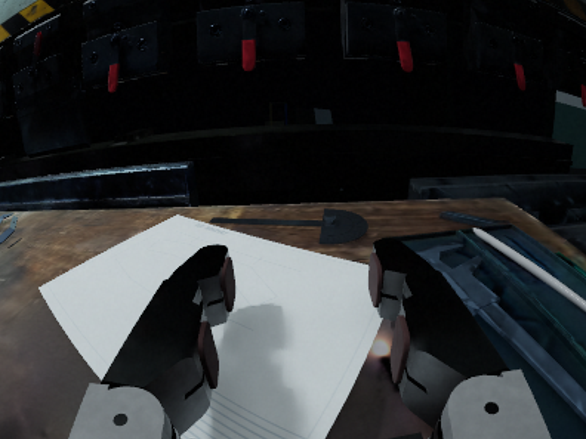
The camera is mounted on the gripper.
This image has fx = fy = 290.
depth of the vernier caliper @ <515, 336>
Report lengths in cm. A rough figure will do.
15 centimeters
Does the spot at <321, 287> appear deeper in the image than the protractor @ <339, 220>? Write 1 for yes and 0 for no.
0
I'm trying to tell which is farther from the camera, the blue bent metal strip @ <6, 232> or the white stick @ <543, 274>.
the blue bent metal strip
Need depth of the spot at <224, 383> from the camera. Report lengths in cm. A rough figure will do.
15 centimeters
